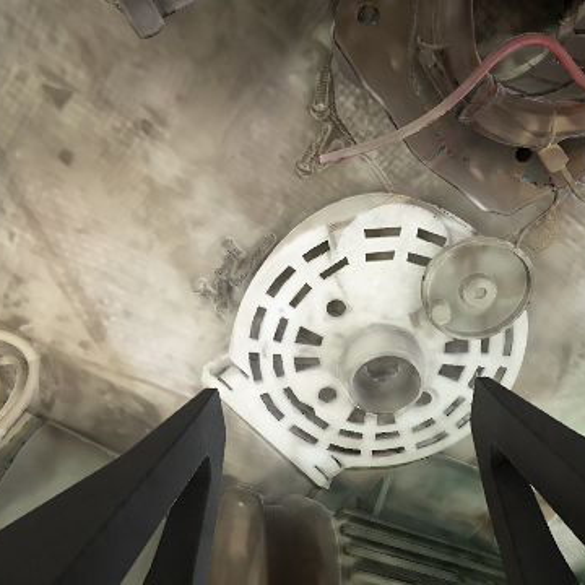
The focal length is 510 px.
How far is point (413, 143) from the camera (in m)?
0.149
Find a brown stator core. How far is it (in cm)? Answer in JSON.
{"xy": [548, 106], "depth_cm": 12.6}
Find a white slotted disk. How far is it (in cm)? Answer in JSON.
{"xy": [387, 325], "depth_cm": 21.1}
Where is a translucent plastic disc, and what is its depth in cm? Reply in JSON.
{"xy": [468, 298], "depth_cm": 19.8}
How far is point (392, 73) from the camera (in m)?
0.140
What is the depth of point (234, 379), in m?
0.220
